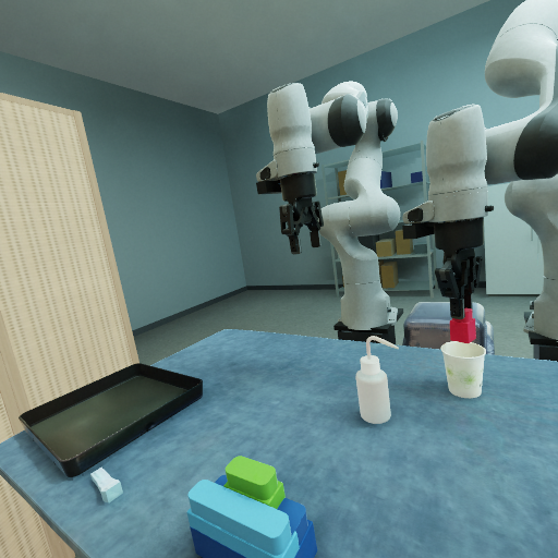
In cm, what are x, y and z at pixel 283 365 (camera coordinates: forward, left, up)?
(83.1, -1.3, -22.4)

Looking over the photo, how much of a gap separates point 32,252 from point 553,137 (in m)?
1.476

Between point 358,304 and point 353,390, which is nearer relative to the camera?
point 353,390

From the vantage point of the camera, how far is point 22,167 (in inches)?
45.47

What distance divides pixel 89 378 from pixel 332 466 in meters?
1.226

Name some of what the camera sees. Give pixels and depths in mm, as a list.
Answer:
- white wash bottle (374,387): 540 mm
- red block (468,329): 568 mm
- green block (249,471): 362 mm
- light blue block (264,534): 304 mm
- white paper cup (472,364): 567 mm
- black tray (77,440): 629 mm

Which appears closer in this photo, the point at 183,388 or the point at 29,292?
the point at 183,388

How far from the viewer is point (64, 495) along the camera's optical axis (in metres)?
0.496

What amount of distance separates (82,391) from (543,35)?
120.9 cm

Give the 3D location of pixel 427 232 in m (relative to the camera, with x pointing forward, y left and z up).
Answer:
(0.598, -0.277, 0.086)

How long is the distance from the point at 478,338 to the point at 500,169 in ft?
1.657

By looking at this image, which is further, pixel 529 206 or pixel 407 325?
pixel 407 325

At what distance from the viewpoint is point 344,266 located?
0.984 metres

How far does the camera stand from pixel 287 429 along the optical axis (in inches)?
22.57

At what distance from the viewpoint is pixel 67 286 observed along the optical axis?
1272 millimetres

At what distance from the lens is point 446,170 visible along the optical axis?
515 mm

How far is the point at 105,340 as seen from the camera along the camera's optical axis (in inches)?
55.25

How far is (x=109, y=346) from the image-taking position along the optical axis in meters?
1.420
